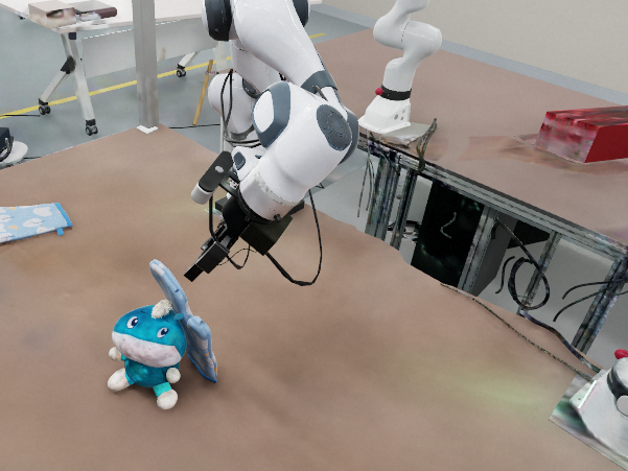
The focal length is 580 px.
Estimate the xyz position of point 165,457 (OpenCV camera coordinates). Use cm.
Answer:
(-26.2, 39.2, 101.4)

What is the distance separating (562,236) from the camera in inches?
76.48

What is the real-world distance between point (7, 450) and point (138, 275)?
20.04 inches

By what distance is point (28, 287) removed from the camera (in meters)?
1.32

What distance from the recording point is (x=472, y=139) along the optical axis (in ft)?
7.49

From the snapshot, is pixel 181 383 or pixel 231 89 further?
pixel 231 89

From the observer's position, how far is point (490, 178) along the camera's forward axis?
2.03m

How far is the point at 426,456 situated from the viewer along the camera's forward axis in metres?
1.09

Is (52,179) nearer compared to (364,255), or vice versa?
(364,255)

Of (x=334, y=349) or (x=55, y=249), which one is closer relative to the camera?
(x=334, y=349)

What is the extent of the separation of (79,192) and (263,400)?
35.61 inches

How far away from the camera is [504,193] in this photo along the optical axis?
1952mm

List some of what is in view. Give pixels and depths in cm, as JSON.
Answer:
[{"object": "small blue doll", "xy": [161, 349], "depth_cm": 102.1}, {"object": "blue oven mitt", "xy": [164, 276], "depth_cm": 102.4}]

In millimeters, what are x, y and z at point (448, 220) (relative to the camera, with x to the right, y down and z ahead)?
(532, -58, 2324)

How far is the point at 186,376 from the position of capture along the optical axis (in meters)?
1.17

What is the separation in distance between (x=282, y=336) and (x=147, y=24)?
3.774ft

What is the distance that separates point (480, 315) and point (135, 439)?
84.3 cm

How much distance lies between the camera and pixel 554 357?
1.34 meters
